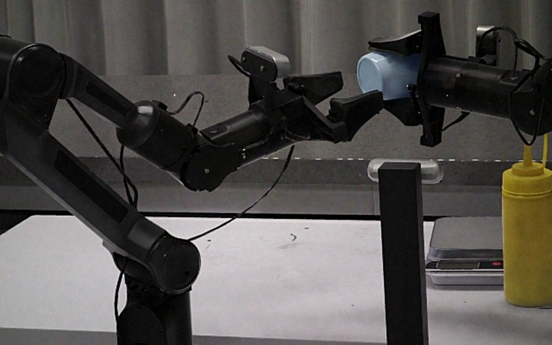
Q: closer one? the surface at (433, 112) / the surface at (49, 106)
A: the surface at (49, 106)
Q: Quick check: how far is the surface at (499, 266) from the surface at (453, 83)? (in m) Roughly is fine.
A: 0.3 m
Q: Give me the depth of the surface at (550, 243). (in m) Roughly is fine.
A: 1.8 m
Q: Is the distance from the camera to the surface at (93, 170) greater than the distance to the surface at (499, 266)? Answer yes or no.
A: yes
Q: i need the depth for the surface at (453, 83)
(in m) Roughly is fine.
A: 1.7 m
Q: What depth does the camera see the surface at (141, 282) at? (in m) Roughly is fine.
A: 1.7 m
Q: Distance from the surface at (93, 170) to the surface at (141, 282)? (in m) Roughly is fine.
A: 0.7 m
